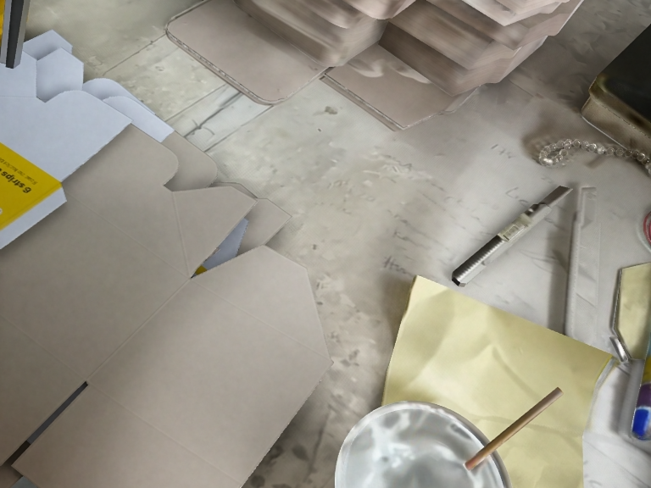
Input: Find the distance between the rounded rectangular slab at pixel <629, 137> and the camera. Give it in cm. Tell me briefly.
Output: Around 53.0cm.
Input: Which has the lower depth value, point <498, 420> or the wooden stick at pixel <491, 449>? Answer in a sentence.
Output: The nearer one is the wooden stick at pixel <491, 449>.
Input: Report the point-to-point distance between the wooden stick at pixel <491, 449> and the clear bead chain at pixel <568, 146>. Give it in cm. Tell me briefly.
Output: Just about 28.9cm.
